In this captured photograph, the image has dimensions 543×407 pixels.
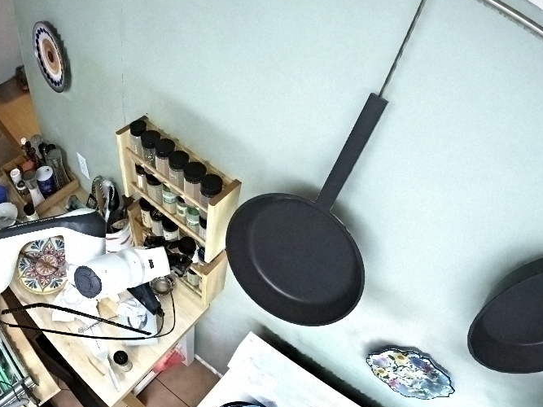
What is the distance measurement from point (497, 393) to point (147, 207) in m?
1.063

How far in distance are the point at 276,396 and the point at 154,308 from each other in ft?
1.669

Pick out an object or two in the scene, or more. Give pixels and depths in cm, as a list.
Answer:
- wooden spice tray [61,193]: 147.0 cm
- wooden spice shelf [213,247]: 87.8 cm
- patterned round plate [35,281]: 121.9 cm

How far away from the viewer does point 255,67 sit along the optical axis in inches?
23.37

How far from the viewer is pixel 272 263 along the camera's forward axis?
71.3cm

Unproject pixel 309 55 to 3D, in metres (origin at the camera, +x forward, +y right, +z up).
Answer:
(0.520, 0.056, 0.221)

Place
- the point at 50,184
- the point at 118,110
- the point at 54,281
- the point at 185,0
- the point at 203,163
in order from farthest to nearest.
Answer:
1. the point at 50,184
2. the point at 54,281
3. the point at 118,110
4. the point at 203,163
5. the point at 185,0

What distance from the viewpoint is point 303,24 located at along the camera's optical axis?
0.493m

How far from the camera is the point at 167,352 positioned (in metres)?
1.216

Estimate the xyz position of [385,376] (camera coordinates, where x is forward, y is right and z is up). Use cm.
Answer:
(87.8, 29.8, -46.4)

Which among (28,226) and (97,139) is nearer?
(28,226)

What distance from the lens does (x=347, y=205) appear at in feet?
2.135

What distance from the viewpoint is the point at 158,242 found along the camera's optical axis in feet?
3.115

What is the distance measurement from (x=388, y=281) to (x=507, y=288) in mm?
287

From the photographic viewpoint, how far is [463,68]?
39.5 cm

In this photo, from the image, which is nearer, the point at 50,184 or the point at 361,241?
the point at 361,241

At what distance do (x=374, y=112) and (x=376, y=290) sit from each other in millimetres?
413

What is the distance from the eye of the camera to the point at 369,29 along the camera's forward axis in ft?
1.448
